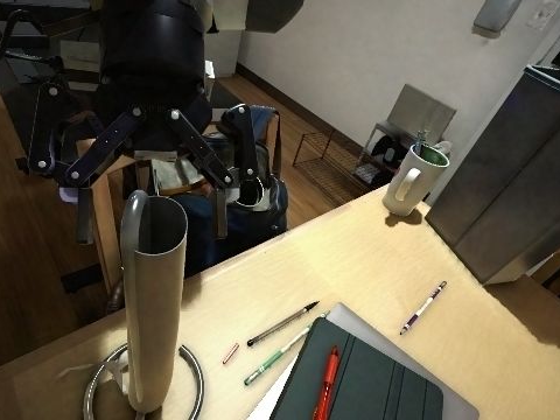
### I'd like the distance from the camera to the red pen at 324,399.
39.5 centimetres.

### Order the brown tube at 161,335 and the spot at 555,333 by distance to the camera: which is closest?
The brown tube at 161,335.

### How far does the camera sit from the white mug at 421,177?
71.8 centimetres.

### Estimate the true distance between the red pen at 324,399 and the white mug at 421,177.
50.3 centimetres.

### Camera-to-spot at 361,324 range?
51.5 centimetres.

### Compared with the spot at 502,309, is the spot at 93,1 closer to the camera? (Y/N)
Y.

### please estimate depth for the spot at 177,169
64.1 centimetres.

### So how far away from us is the spot at 222,26 in this picture?
33.9 centimetres.

